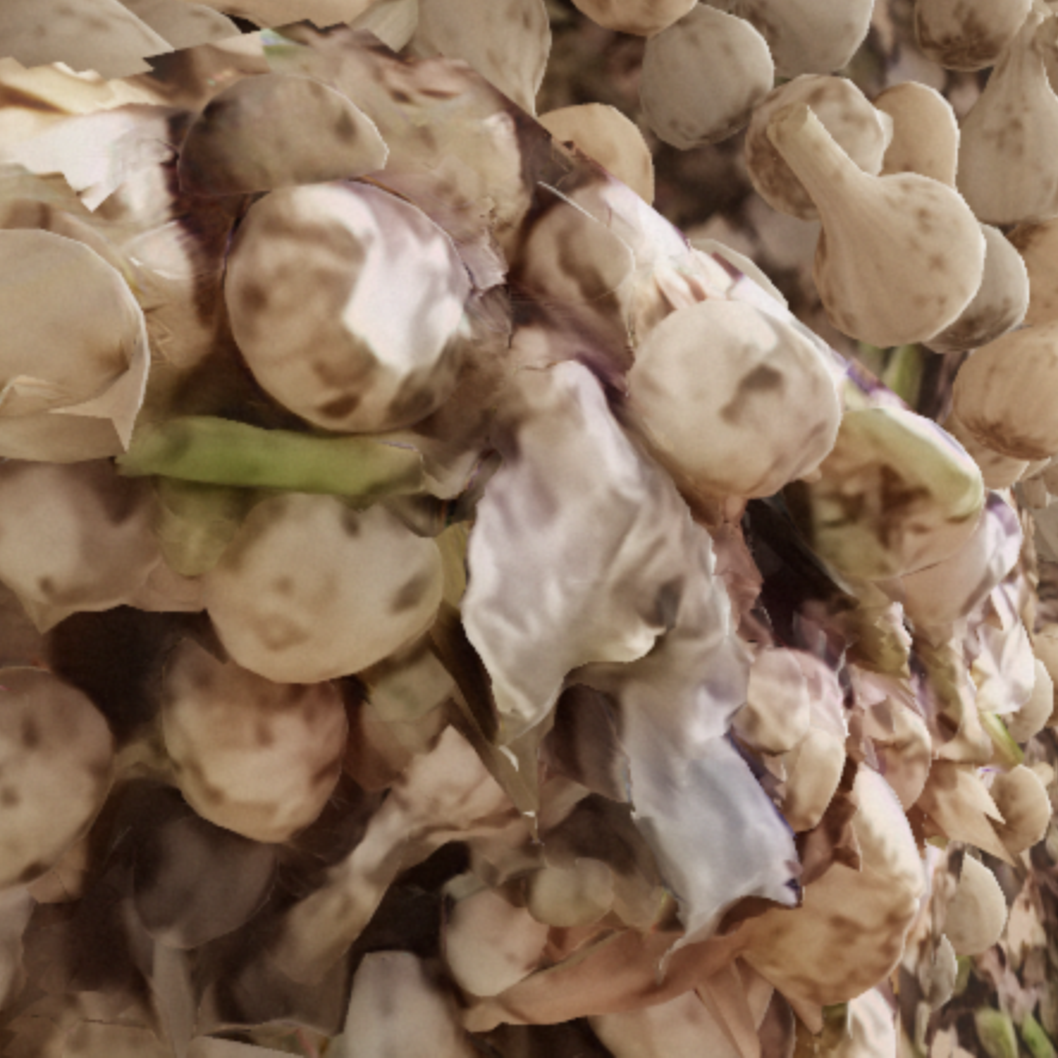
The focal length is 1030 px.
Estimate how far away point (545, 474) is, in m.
0.175
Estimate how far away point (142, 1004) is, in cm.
20.8
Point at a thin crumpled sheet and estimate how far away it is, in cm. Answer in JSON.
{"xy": [607, 598], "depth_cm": 16.4}
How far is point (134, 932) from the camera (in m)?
0.218
